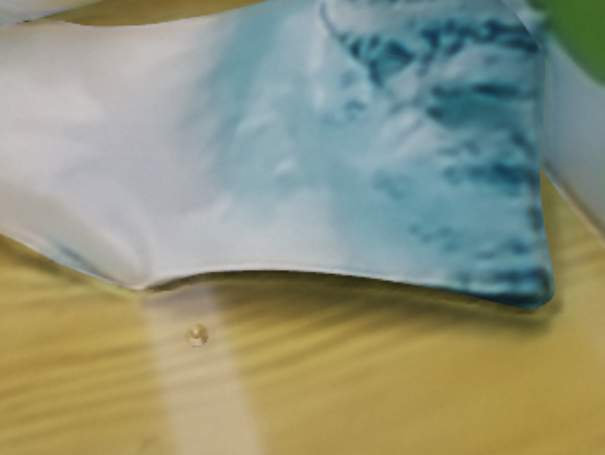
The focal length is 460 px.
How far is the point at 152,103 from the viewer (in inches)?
7.61

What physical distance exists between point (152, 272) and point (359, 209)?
82mm

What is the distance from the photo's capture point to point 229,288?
0.18 meters

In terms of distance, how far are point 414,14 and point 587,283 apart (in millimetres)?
125

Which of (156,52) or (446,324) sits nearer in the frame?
(446,324)

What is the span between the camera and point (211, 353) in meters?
0.17

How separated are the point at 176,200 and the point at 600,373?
6.10 inches

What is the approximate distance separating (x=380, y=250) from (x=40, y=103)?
0.16 metres

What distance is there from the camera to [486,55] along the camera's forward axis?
0.637 ft

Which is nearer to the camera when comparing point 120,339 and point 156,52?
point 120,339

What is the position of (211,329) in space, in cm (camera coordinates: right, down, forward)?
(-3.5, 3.7, 17.3)

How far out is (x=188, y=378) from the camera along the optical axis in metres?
0.17

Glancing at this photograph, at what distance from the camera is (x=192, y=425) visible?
0.16 meters

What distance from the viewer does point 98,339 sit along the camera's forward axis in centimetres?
16.7

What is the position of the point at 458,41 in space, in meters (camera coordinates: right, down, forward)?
(0.061, -0.076, 0.199)

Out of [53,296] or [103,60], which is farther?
[103,60]

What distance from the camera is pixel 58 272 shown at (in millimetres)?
178

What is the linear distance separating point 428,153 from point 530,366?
0.08 m

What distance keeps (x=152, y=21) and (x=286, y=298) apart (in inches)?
7.18

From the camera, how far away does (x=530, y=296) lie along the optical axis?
0.597 ft

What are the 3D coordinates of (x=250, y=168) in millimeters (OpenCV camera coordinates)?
(-22, -24, 181)
